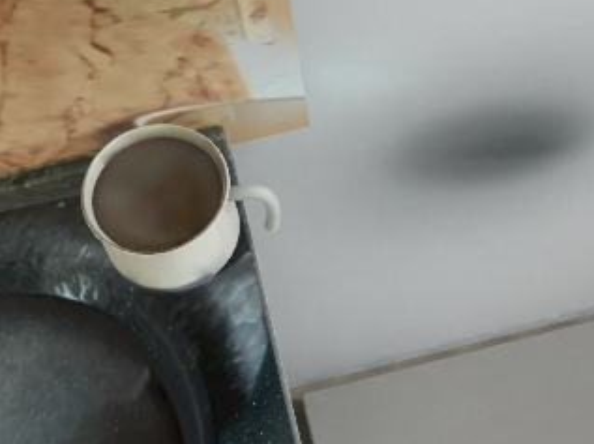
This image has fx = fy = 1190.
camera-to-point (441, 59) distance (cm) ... 121.5
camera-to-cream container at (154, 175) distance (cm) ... 115.3
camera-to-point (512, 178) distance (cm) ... 150.8
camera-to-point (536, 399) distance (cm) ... 195.0
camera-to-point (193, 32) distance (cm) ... 107.3
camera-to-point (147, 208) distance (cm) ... 113.7
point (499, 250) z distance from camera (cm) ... 171.2
